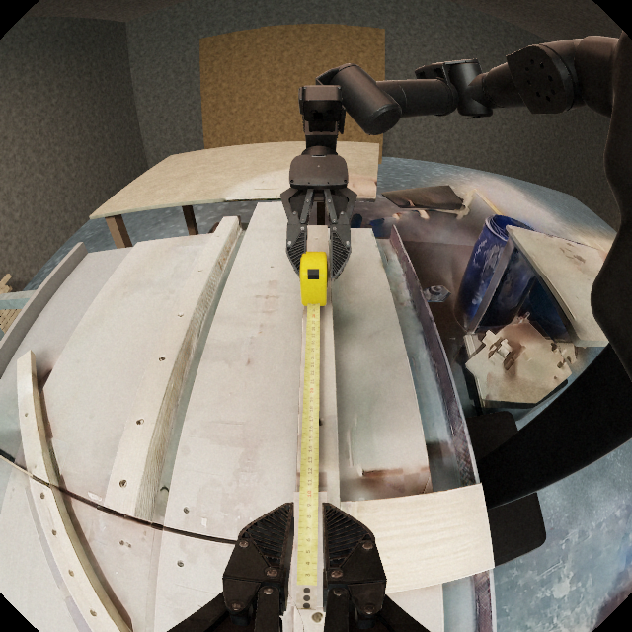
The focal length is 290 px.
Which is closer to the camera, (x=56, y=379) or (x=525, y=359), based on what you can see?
(x=56, y=379)

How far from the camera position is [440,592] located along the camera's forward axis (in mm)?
160

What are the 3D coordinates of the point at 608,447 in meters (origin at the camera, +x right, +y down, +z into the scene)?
(0.448, 0.201, 0.244)

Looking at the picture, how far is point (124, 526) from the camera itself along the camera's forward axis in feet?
0.647

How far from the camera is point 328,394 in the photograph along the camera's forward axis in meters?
0.282

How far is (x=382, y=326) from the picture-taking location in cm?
39.8

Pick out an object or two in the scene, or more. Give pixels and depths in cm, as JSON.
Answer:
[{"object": "yellow tape measure", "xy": [307, 587], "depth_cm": 14.8}]

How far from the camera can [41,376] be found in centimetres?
33.6

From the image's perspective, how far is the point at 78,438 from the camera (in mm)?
259

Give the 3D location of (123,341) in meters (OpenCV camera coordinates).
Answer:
(-0.295, 0.039, 0.376)

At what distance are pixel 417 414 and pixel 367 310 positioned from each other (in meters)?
0.172

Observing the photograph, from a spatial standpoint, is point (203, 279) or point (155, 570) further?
point (203, 279)

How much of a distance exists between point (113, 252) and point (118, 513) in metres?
0.624

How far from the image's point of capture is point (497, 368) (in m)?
1.122

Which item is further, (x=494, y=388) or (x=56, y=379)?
(x=494, y=388)

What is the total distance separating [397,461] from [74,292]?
69.9 centimetres

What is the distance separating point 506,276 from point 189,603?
150.6 centimetres

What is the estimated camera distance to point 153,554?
0.183m
